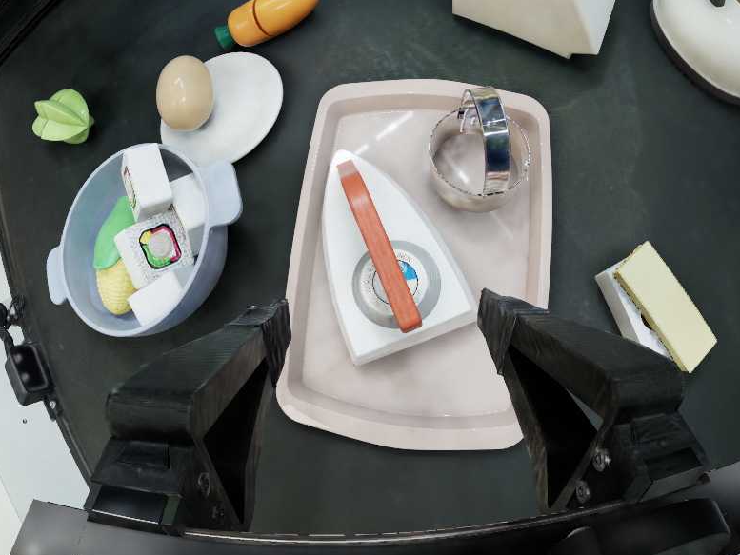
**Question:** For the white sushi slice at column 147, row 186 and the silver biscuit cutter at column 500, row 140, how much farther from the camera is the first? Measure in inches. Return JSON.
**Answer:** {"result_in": 1.3}

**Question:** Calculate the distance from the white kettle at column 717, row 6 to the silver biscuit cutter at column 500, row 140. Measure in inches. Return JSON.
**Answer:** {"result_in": 8.7}

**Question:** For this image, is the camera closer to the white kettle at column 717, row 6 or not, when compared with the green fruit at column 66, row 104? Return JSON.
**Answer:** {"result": true}

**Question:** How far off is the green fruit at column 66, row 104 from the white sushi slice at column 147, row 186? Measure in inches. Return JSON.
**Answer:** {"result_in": 7.0}

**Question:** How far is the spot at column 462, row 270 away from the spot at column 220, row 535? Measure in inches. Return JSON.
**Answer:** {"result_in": 8.2}

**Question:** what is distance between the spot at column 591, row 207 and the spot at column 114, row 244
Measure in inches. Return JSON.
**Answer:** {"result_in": 11.7}

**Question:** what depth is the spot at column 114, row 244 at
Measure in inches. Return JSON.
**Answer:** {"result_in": 9.2}

